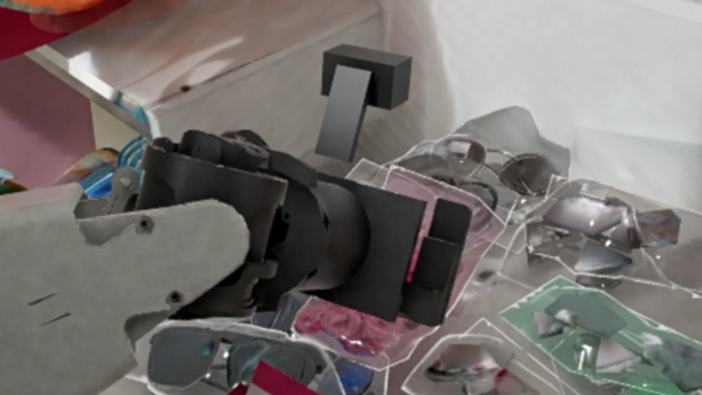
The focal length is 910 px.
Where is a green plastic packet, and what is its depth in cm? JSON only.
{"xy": [579, 316], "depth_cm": 57.1}
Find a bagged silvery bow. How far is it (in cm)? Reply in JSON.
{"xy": [628, 231], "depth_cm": 60.1}
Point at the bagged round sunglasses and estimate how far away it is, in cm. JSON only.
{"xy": [504, 137], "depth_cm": 72.8}
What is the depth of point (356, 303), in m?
0.478
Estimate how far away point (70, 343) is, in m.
0.331
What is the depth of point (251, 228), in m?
0.364
